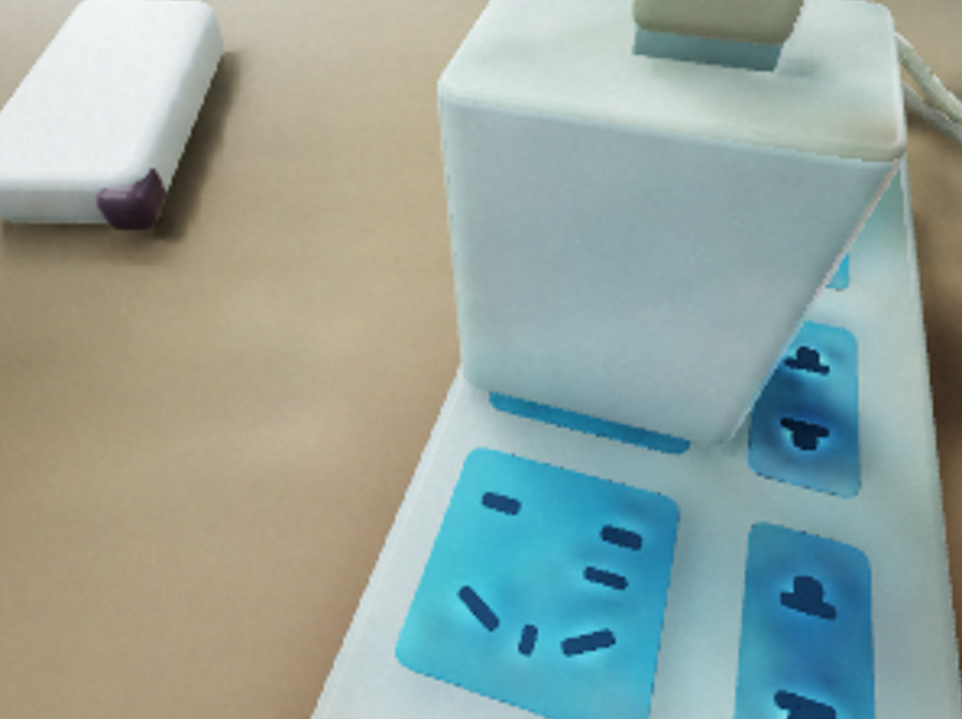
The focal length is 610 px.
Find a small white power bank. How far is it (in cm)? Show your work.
Pixel: (56, 137)
Edges: (24, 81), (184, 143)
Size in pixels = √((184 - 24)² + (143 - 81)²) = 172 px
Physical size ≈ 4.8 cm
Distance = focal length · physical size / size in pixels = 610 · 4.8 / 172 = 17.0 cm
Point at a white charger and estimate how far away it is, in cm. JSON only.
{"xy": [675, 160], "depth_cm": 5.8}
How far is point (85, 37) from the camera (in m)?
0.19
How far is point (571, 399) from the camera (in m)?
0.10
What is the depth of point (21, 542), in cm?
12.0
